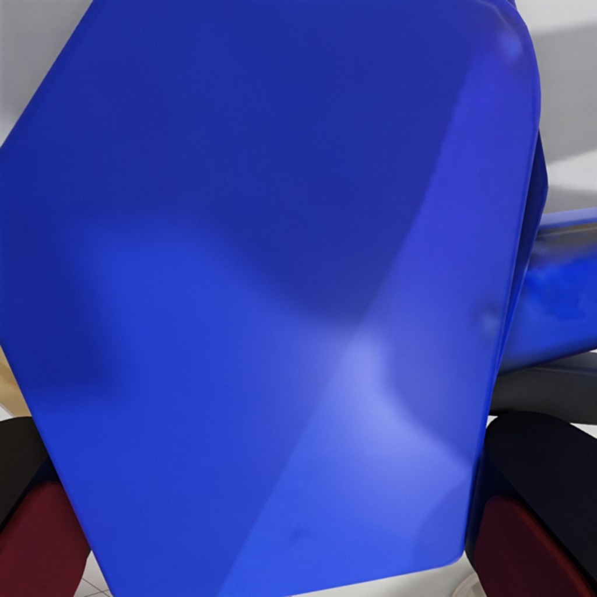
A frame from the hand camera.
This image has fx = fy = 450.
(1) Find the distance between the spot at x=296, y=426 and the spot at x=572, y=420.
A. 5.7 in
B. 3.0 in
Solution: B. 3.0 in
(2) please estimate depth for the spot at x=572, y=420
A. 8.6 in
B. 4.7 in
C. 2.6 in
Solution: B. 4.7 in
(3) Using depth, how far is the spot at x=531, y=282 from the spot at x=409, y=534?
A. 2.6 in
B. 1.3 in
C. 1.8 in
Solution: A. 2.6 in
(4) Is the spot at x=529, y=373 at a shallower depth than the spot at x=263, y=228?
A. No
B. Yes
Solution: A. No
(5) The spot at x=578, y=243 — depth?
A. 6.9 in
B. 3.8 in
Solution: B. 3.8 in
(6) Estimate depth: the spot at x=296, y=426.
A. 3.8 in
B. 2.0 in
Solution: A. 3.8 in
(7) For this image, determine the depth of the spot at x=531, y=282.
A. 0.9 in
B. 3.9 in
C. 8.1 in
D. 1.9 in
Solution: B. 3.9 in
(8) Is distance camera to the spot at x=409, y=534 smaller than 3.4 in?
A. No
B. Yes
Solution: A. No
